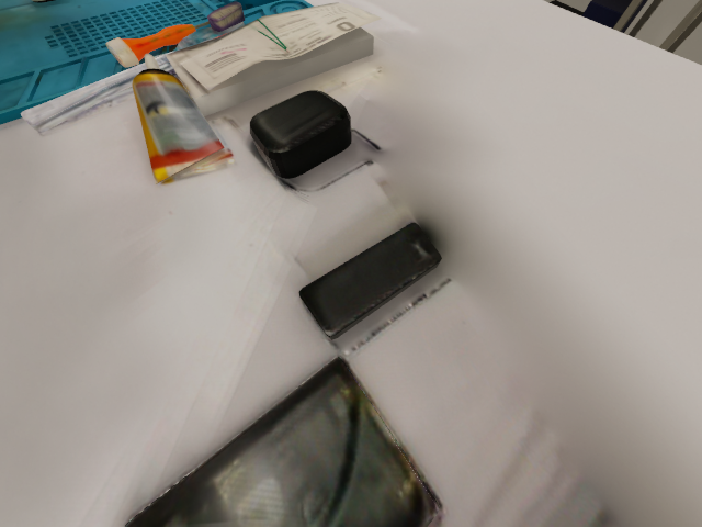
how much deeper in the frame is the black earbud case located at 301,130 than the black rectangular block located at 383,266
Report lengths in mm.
Around 30 mm
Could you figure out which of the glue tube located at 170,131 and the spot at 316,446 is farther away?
The glue tube located at 170,131
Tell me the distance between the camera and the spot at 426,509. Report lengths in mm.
Around 88 mm
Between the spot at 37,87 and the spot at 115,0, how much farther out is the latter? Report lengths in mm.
Around 65 mm
